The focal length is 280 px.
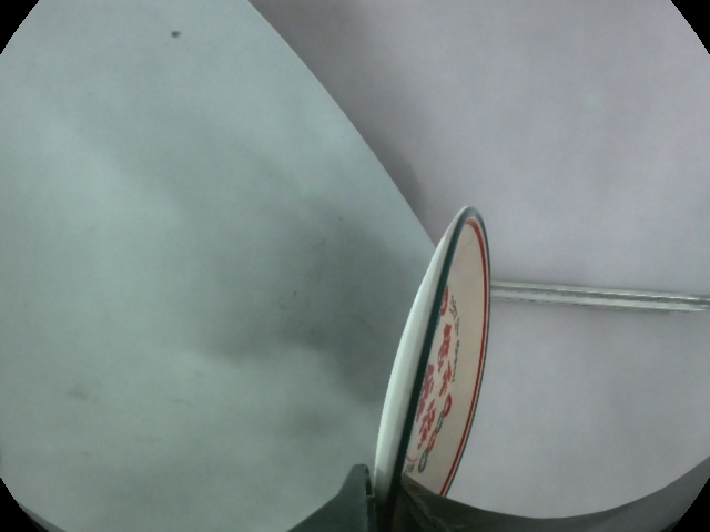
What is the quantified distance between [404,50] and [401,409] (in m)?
0.192

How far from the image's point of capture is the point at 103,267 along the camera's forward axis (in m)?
0.062

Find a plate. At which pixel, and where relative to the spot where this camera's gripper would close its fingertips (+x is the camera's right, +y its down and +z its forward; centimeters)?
[407, 430], offset (0.4, -3.2, -2.5)

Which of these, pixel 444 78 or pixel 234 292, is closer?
pixel 234 292

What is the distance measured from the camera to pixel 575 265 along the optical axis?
31.5 centimetres

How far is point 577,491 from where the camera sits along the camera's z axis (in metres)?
0.247

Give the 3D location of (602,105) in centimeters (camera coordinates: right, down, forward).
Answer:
(16.6, -10.8, 11.7)

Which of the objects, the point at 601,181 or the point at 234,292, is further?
the point at 601,181

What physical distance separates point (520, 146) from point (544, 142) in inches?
0.80

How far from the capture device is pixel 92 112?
0.051 metres

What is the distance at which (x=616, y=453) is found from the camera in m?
0.238

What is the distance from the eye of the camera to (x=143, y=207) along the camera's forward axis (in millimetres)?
72

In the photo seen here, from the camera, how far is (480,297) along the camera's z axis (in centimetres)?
20.6

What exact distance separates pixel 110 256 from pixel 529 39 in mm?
220

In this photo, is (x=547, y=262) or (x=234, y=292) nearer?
(x=234, y=292)

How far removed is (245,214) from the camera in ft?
0.348

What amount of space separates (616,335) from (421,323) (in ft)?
1.607

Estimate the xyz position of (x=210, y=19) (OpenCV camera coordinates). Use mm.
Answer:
(-60, -102, 75)
